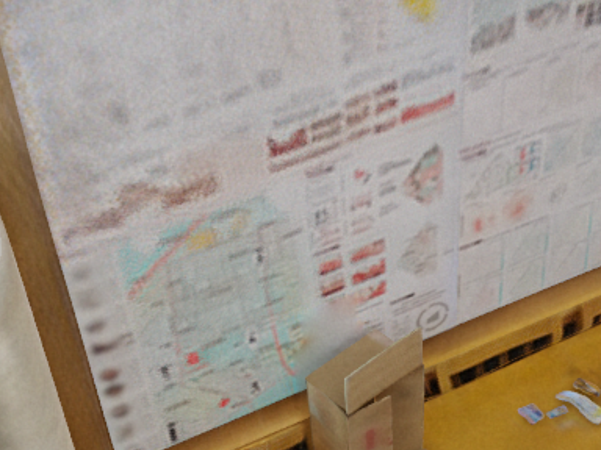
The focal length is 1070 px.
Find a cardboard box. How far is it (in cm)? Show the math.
Pixel: (359, 413)
Edge pixels: (311, 436), (423, 412)
Size in pixels = √((423 − 311)² + (436 − 412)²) = 115 px
Real size ≈ 25.6 cm
Depth = focal length × real size / size in pixels = 1070 × 25.6 / 115 = 238.2 cm
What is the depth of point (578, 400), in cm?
253.6
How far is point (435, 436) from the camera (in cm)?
249.8
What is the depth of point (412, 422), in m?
2.395
